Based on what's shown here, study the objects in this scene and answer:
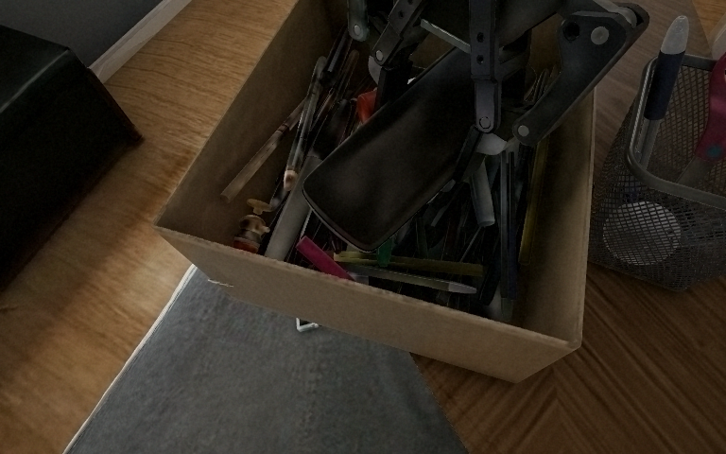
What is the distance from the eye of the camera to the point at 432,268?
24.6 cm

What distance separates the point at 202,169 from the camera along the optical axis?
0.742 feet

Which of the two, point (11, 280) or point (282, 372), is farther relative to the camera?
point (11, 280)

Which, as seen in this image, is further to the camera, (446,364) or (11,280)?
(11,280)

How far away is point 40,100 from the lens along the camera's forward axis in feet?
4.199

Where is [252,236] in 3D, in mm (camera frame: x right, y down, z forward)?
(-72, 6, 263)

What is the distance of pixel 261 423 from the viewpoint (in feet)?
2.281

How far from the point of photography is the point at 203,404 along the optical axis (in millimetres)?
725

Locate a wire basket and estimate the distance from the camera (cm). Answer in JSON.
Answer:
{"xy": [601, 198], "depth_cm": 24.2}

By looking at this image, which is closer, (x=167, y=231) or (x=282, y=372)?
(x=167, y=231)

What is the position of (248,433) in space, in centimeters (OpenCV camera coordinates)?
(-19.7, 35.5, 68.9)

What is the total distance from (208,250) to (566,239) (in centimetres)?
18.2

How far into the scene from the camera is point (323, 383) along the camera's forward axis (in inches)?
27.94

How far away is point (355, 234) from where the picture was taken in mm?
207

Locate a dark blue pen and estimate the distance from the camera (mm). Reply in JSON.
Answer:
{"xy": [678, 37], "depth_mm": 203}

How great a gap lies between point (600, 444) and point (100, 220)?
170.6 cm

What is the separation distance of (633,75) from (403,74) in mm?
270

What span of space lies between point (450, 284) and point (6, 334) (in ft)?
5.485

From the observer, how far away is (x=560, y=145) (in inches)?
10.89

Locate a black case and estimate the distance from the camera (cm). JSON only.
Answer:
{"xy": [352, 190], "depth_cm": 21.2}
